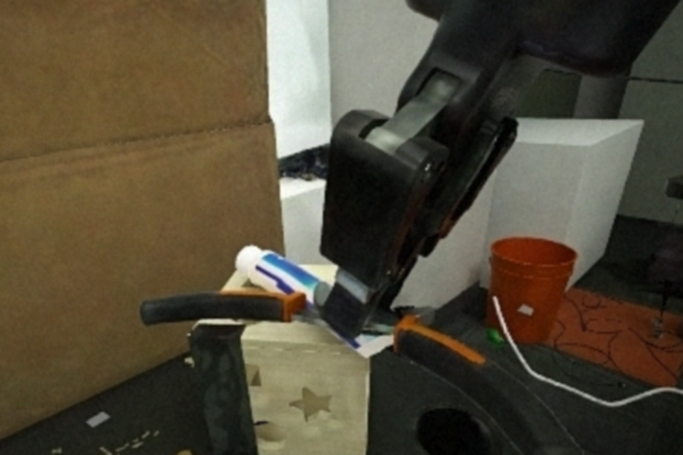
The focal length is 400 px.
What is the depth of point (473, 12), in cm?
10.4
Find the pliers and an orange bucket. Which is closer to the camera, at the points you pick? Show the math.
Pliers: pixel (527, 422), depth ~ 11.6 cm
Orange bucket: pixel (521, 267), depth ~ 153.6 cm
Depths: 11.6 < 153.6
Answer: pliers
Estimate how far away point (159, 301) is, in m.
0.218
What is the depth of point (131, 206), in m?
0.424
